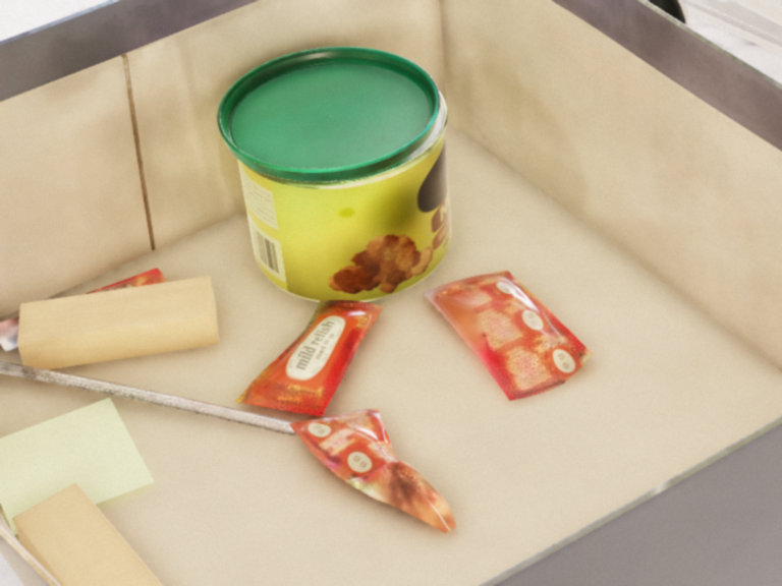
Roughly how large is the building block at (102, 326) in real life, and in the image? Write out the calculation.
True size ~ 7.7 cm
Edges: (17, 339), (215, 310)
Apparent size = sqrt((215 - 17)**2 + (339 - 310)**2) = 200 px
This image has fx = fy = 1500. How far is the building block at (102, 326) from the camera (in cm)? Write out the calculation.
Depth = focal length * true size / apparent size = 1500 * 7.7 / 200 = 57.8 cm
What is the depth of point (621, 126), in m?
0.577
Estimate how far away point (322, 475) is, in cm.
53.0
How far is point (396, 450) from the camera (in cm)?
53.7
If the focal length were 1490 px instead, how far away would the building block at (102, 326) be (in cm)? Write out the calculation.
Depth = focal length * true size / apparent size = 1490 * 7.7 / 200 = 57.4 cm
